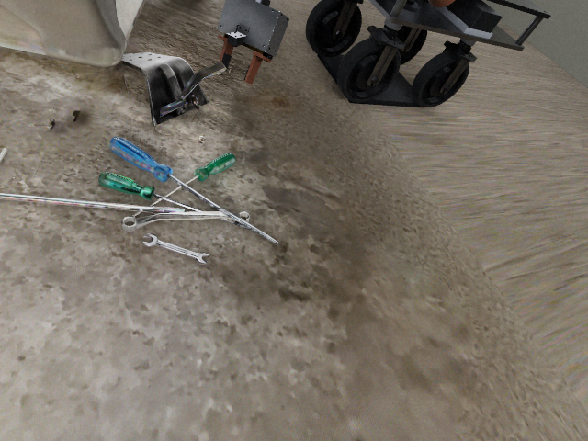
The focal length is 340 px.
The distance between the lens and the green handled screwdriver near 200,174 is 0.659 m.
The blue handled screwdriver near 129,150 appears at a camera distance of 0.626 m.
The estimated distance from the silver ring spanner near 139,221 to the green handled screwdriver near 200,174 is 0.153 m.
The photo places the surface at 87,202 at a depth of 0.556 m.
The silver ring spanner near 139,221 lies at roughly 0.565 m from the camera.
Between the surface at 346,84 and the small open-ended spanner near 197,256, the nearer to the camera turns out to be the small open-ended spanner near 197,256.
